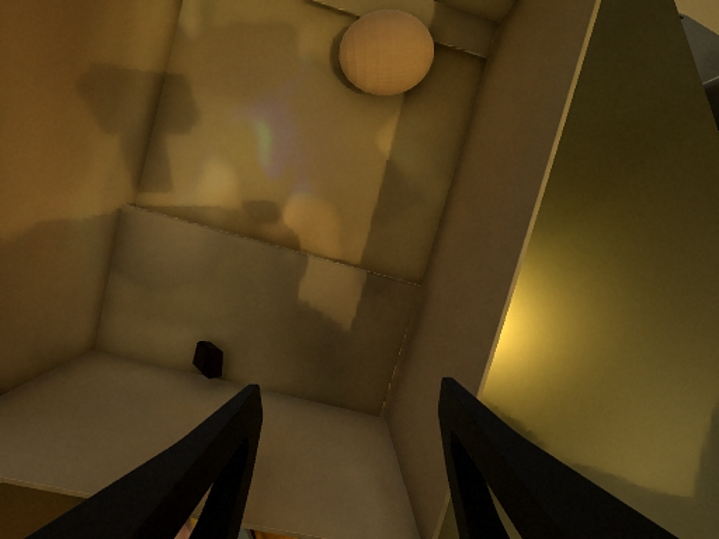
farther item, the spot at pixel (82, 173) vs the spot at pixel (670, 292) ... spot at pixel (670, 292)
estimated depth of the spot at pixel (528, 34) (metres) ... 0.188
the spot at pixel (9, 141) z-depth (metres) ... 0.151
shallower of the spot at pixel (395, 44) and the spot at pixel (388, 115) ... spot at pixel (395, 44)
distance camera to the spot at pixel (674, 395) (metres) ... 0.311
